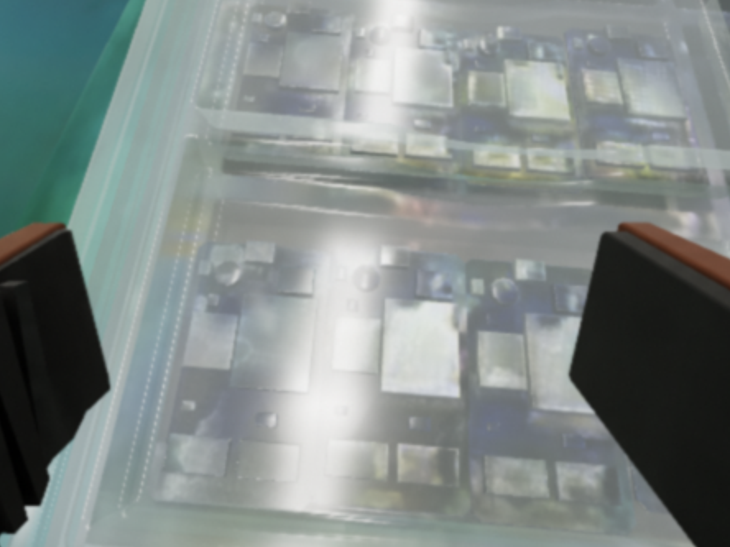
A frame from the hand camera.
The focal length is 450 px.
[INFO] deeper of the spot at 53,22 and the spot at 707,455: spot at 53,22
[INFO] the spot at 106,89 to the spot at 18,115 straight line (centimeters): 3.9
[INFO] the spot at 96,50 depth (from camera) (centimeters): 20.5
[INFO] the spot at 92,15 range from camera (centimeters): 21.2
